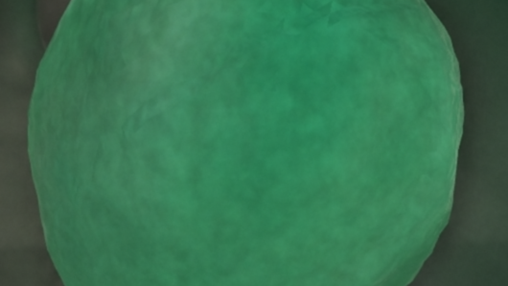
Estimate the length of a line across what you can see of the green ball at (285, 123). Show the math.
Real span: about 5.6 cm
Opposite edges: (32, 175), (461, 88)
Span in pixels = sqrt((461 - 32)^2 + (175 - 88)^2) = 438 px
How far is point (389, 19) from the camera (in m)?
0.069
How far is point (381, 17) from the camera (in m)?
0.069
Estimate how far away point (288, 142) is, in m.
0.062
